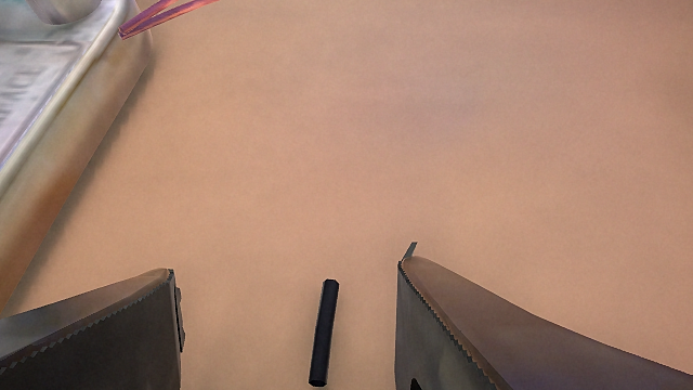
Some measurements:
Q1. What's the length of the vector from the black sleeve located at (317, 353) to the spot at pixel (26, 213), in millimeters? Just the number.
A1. 62

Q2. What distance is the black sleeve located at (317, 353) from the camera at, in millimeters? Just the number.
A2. 95

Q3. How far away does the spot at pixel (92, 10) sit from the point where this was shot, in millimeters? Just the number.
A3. 141

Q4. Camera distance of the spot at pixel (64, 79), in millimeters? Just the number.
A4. 125

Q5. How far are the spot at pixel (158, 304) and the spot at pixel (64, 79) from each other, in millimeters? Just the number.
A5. 75

